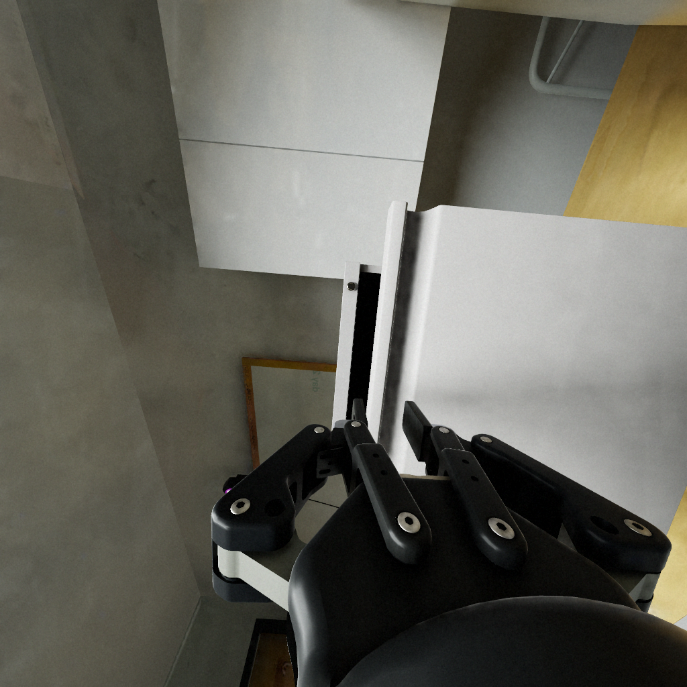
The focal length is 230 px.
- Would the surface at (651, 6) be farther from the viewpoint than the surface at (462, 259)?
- yes
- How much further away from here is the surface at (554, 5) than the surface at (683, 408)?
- ~20.0 centimeters
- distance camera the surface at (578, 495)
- ~8.0 centimeters
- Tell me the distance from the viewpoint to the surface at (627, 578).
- ~6.3 centimeters
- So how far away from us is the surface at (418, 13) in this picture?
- ~58.0 centimeters
